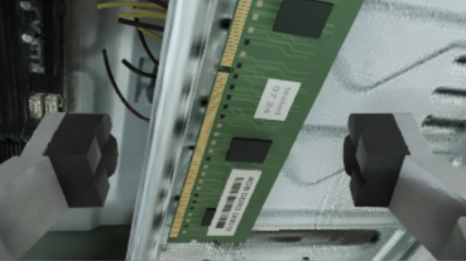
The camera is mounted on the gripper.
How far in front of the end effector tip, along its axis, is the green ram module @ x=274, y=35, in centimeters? roughly 0.7 centimeters
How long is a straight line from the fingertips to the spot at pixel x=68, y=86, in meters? roughly 0.224 meters
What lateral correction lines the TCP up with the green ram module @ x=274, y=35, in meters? 0.011 meters right
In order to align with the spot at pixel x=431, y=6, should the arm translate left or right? right
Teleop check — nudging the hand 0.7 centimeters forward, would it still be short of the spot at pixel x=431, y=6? yes
